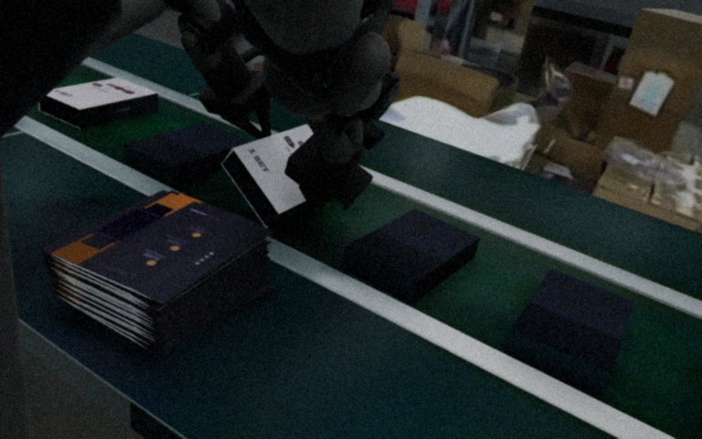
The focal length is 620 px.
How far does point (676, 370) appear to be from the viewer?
71.0cm

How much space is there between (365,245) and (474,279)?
0.156 m

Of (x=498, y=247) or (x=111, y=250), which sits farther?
(x=498, y=247)

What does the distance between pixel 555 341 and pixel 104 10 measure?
620 millimetres

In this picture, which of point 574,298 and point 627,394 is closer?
point 627,394

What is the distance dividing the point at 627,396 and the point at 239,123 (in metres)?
0.580

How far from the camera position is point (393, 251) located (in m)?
0.786

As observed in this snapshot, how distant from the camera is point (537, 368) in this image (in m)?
0.674

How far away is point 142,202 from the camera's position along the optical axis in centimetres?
69.2

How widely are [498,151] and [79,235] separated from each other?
1.941 m

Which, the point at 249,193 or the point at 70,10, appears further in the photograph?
the point at 249,193

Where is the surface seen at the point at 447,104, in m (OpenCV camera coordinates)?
(0.414, -0.493, 2.665)

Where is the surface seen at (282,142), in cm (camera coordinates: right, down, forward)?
(-10.0, -11.3, 90.9)

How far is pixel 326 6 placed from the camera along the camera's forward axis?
316 millimetres

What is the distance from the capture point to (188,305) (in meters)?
0.579

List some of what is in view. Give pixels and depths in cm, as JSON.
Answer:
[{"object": "white box", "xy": [113, 102], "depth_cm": 109.3}, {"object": "dark navy box", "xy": [573, 312], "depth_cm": 72.4}]

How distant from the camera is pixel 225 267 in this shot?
623 millimetres

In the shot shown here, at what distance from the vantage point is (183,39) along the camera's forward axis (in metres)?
0.738
